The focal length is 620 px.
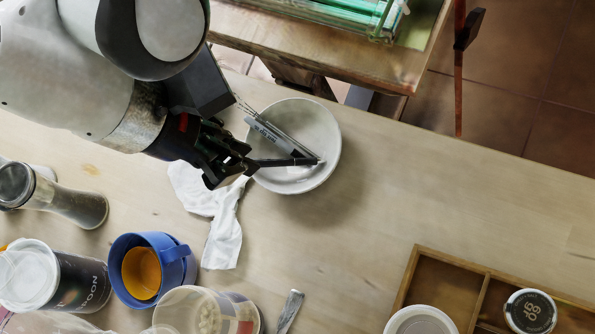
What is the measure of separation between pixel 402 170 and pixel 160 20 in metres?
0.485

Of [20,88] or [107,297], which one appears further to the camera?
[107,297]

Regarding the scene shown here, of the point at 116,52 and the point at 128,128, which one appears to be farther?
the point at 128,128

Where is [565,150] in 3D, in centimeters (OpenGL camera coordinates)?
(72.9, 4.4, -169.7)

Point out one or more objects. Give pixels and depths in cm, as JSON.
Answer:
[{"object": "grey marker", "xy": [263, 130], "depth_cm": 89.1}, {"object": "black pen", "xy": [298, 162], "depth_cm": 88.3}, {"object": "pepper grinder", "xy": [47, 195], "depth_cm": 84.9}, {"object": "white lidded container", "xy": [31, 270], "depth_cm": 78.0}]

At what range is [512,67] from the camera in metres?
1.794

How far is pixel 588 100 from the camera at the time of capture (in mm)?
1715

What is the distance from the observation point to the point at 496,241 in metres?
0.822

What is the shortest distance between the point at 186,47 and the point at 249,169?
0.947 feet

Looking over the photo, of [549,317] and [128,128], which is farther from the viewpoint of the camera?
[549,317]

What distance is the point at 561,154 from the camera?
169.8 cm

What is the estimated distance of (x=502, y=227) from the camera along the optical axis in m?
0.825

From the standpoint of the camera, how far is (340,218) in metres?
0.885

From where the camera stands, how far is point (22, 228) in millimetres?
1019

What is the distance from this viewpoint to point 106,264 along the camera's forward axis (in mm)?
959

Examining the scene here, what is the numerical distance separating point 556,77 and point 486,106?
205 millimetres

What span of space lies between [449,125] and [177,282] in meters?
1.154

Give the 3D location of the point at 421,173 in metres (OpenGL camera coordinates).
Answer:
(0.174, -0.009, -0.871)
